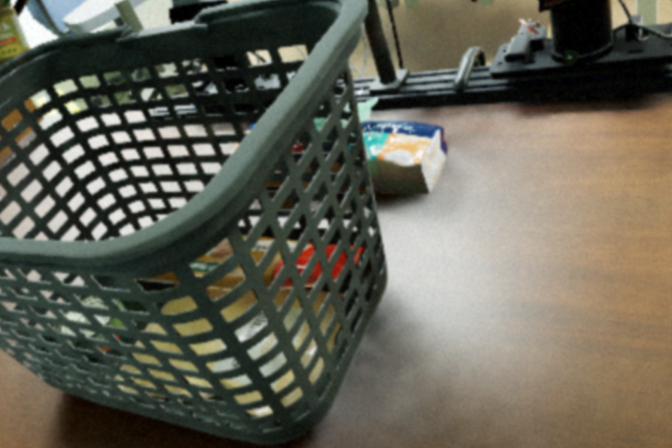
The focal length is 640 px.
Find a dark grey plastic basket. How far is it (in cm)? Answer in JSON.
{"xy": [218, 210], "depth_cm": 32.4}
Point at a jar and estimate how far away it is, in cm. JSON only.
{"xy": [0, 45], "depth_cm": 73.9}
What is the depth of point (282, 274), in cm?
41.7
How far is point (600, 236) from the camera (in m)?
0.580
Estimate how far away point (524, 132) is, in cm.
73.3
